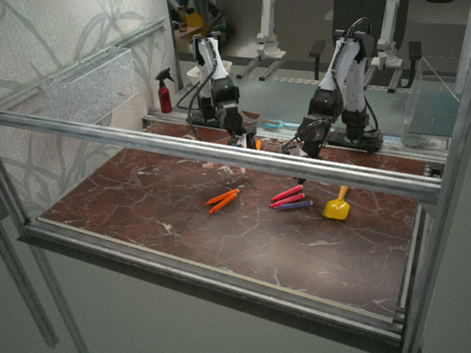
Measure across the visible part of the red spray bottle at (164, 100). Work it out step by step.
Real size ≈ 11.7 cm
Edge pixels: (162, 87), (167, 113)
Apparent size = √((167 - 162)² + (113 - 87)²) = 26 px
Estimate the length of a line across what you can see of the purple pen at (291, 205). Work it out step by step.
Real size ≈ 12.5 cm
Edge pixels: (272, 208), (312, 202)
Apparent size = √((312 - 272)² + (208 - 202)²) = 40 px
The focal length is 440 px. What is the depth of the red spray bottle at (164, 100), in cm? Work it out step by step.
Depth = focal length · real size / apparent size = 440 · 11.7 / 26 = 198.0 cm
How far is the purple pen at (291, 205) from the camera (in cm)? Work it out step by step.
Depth = focal length · real size / apparent size = 440 · 12.5 / 40 = 137.5 cm
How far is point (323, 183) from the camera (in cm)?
144.0
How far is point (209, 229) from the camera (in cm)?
129.3
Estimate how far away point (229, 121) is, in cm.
132.4
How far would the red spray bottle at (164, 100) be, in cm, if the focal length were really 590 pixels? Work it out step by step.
Depth = focal length · real size / apparent size = 590 · 11.7 / 26 = 265.5 cm
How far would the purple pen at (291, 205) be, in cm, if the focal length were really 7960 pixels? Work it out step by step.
Depth = focal length · real size / apparent size = 7960 · 12.5 / 40 = 2487.5 cm
